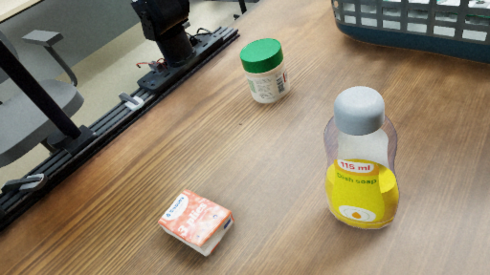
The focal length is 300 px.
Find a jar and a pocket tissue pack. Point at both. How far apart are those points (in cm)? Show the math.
Jar: at (277, 82), depth ≈ 46.5 cm
Pocket tissue pack: at (190, 223), depth ≈ 33.8 cm
Gap across the image ≈ 21.2 cm
Depth gap = 46.5 − 33.8 = 12.7 cm
Straight-line distance = √(gap across the image² + depth gap²) = √(21.2² + 12.7²) = 24.7 cm
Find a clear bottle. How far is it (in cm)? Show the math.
Position in the image: (364, 176)
Edges: (325, 172), (395, 171)
Size in pixels = √((395 − 325)² + (172 − 171)²) = 70 px
Physical size ≈ 5.8 cm
Depth = focal length × physical size / size in pixels = 300 × 5.8 / 70 = 24.9 cm
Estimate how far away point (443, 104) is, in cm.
39.7
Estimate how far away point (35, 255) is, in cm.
40.9
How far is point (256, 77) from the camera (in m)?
0.457
